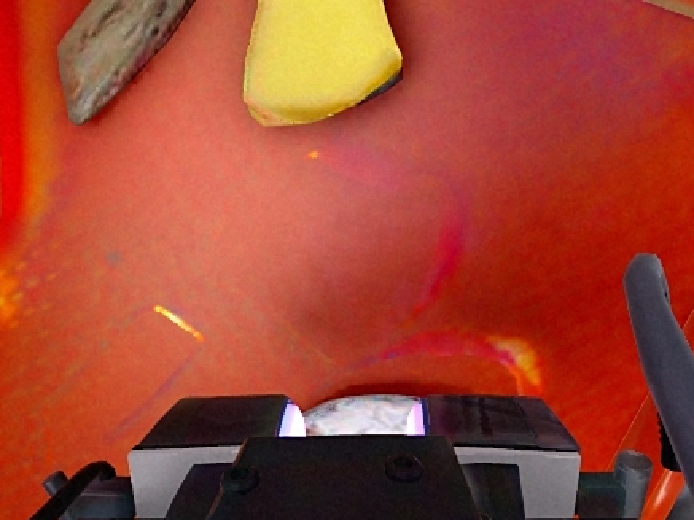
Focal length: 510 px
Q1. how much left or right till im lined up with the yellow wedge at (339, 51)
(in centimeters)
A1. 0.5cm to the left

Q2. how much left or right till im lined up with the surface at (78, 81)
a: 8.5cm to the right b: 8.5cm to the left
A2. b

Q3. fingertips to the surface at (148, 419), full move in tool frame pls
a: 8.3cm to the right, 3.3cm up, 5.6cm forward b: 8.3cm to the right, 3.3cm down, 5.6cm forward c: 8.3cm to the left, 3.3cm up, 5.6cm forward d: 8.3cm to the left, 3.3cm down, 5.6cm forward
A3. d

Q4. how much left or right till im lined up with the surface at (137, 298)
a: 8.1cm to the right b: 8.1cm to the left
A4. b

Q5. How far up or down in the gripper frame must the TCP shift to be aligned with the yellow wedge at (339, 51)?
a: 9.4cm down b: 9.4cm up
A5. b

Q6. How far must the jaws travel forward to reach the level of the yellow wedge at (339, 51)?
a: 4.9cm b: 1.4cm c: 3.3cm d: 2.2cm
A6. c

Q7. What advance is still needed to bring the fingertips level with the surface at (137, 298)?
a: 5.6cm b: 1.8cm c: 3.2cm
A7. a

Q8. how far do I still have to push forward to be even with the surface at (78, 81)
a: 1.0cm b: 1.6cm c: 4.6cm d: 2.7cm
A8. c

